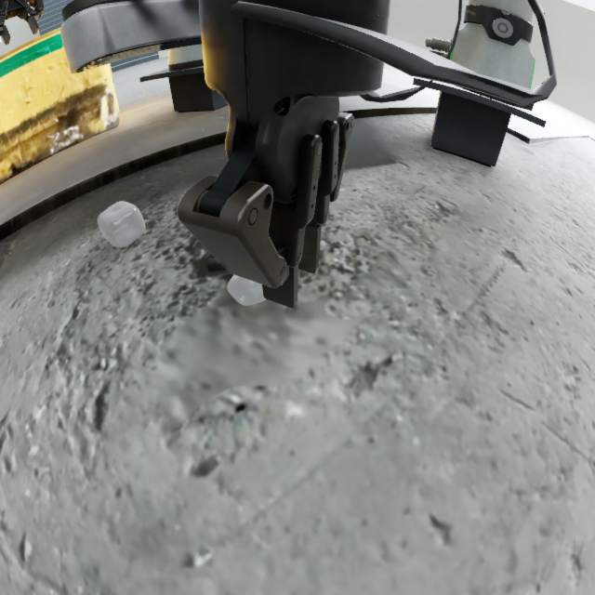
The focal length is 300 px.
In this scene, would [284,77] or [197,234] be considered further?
[197,234]

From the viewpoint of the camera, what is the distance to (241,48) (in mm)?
73

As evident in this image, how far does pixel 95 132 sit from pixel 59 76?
0.636ft

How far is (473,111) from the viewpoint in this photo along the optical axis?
0.39 m

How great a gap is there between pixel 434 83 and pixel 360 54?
422mm

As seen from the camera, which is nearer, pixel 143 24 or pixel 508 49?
pixel 143 24

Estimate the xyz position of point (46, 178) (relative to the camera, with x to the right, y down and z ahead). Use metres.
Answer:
(-0.502, -0.237, 0.430)

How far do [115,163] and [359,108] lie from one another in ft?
1.69

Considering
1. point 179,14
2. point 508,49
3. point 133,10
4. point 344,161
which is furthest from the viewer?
point 508,49

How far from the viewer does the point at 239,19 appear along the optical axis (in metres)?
0.07

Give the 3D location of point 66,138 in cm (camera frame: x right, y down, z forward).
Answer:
(-59.5, -40.8, 54.7)

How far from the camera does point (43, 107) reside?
45.1 centimetres

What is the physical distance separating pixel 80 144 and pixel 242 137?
0.80 meters

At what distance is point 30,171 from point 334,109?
81.7cm

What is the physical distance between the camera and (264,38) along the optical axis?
69 millimetres

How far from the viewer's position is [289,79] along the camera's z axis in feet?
0.26

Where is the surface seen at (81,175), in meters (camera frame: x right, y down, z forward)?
(-0.373, -0.211, 0.402)

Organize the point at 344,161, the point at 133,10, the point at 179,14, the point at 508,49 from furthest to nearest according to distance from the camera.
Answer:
the point at 508,49
the point at 344,161
the point at 179,14
the point at 133,10

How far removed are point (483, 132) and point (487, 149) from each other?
0.03m

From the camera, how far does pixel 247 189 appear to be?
9.5 cm

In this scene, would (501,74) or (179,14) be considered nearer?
(179,14)

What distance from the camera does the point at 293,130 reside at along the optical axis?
0.337ft

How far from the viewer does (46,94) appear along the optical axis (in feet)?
1.42
